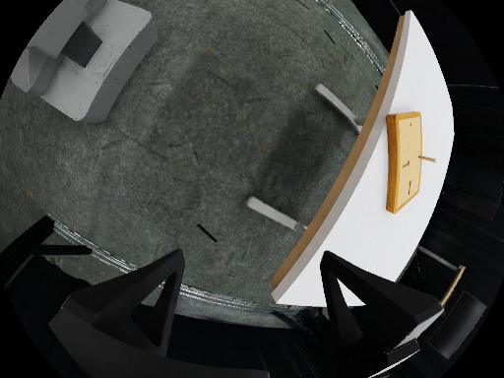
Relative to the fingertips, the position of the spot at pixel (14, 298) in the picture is lower.
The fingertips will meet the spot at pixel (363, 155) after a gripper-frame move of 17 cm to the right, 4 cm up and 16 cm forward.
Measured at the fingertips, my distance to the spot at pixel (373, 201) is 25 cm.
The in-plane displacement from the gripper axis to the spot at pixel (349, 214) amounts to 14 cm to the right and 4 cm down.
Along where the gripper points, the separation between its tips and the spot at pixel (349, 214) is 13 cm.
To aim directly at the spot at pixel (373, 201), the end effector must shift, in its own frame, down.
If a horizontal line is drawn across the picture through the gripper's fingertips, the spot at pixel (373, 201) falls above it.
